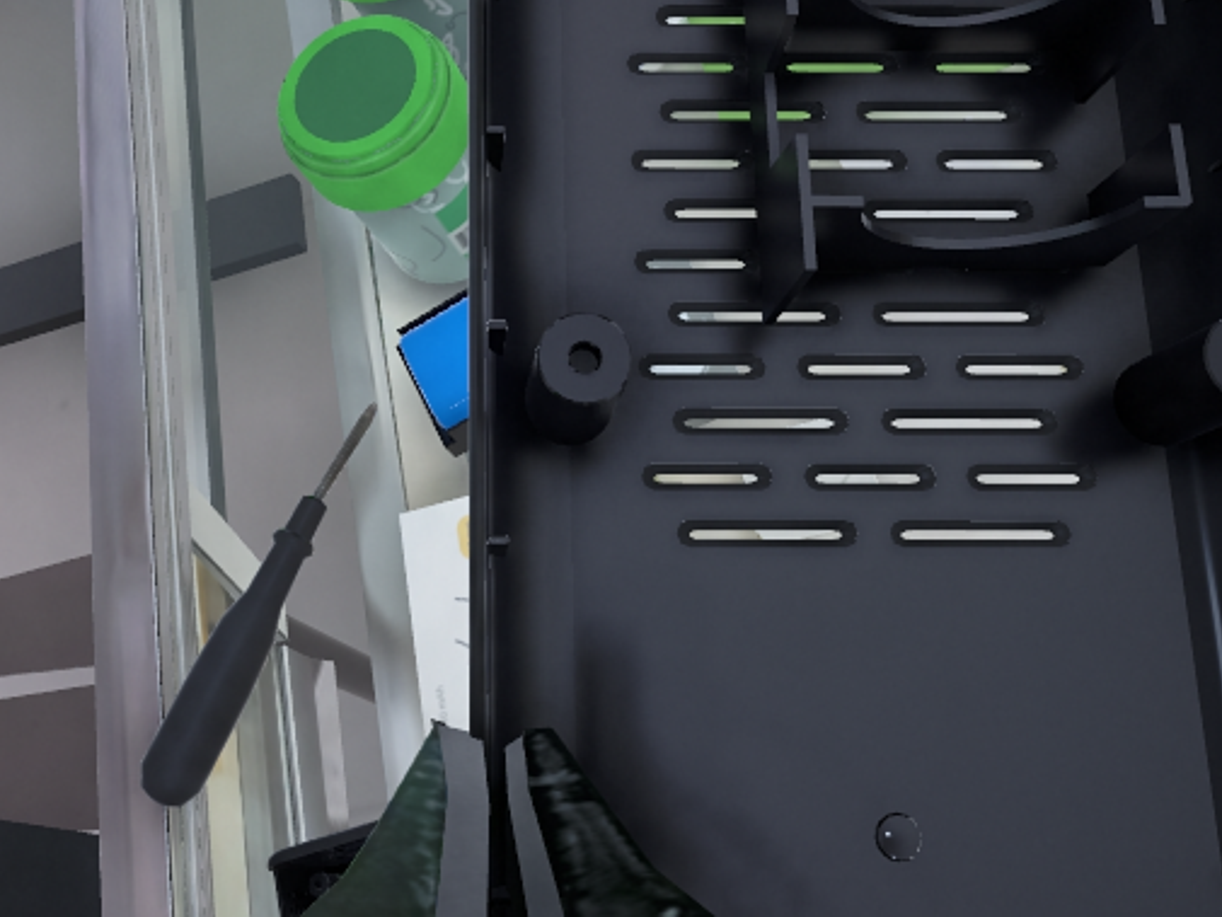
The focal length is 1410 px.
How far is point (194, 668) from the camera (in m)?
0.43
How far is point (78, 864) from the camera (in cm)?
63.3
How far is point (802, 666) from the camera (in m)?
0.14
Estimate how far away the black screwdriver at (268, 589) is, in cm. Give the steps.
Physical span ≈ 13.3 cm
Opposite edges: (157, 802), (361, 413)
Span in pixels = √((361 − 157)² + (802 − 413)²) = 439 px
Depth = focal length × physical span ÷ span in pixels = 1410 × 13.3 ÷ 439 = 42.7 cm
